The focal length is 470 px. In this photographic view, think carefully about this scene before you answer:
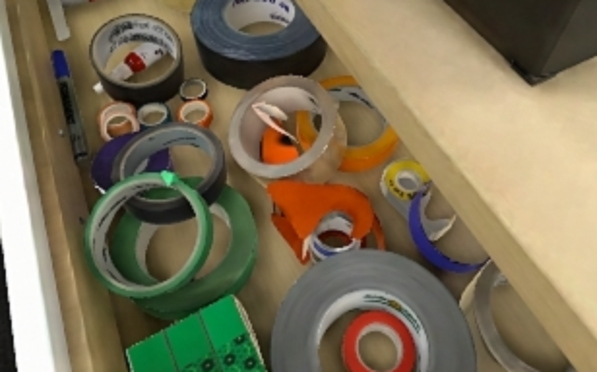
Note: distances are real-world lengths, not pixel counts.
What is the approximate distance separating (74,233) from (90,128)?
0.16 metres

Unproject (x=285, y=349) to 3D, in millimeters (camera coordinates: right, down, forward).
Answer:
(-6, 104, 340)

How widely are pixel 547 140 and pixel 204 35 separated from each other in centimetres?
35.5

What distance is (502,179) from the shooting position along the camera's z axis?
278 millimetres

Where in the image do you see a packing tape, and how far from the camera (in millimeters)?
(274, 99), 447 millimeters

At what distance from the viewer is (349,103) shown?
0.51m

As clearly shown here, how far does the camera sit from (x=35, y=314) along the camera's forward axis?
299mm

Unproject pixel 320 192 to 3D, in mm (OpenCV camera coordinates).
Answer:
(20, 0, 392)

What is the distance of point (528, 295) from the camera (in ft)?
0.90

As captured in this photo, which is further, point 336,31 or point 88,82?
point 88,82

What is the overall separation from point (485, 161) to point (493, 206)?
0.03m

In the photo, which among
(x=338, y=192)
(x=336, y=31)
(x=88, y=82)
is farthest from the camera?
(x=88, y=82)

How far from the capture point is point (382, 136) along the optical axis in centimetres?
45.4

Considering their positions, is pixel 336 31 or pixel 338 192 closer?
pixel 336 31

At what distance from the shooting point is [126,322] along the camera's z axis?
0.40 m

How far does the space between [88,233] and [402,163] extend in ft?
0.90

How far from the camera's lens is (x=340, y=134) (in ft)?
1.37

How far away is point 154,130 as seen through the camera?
1.433 ft
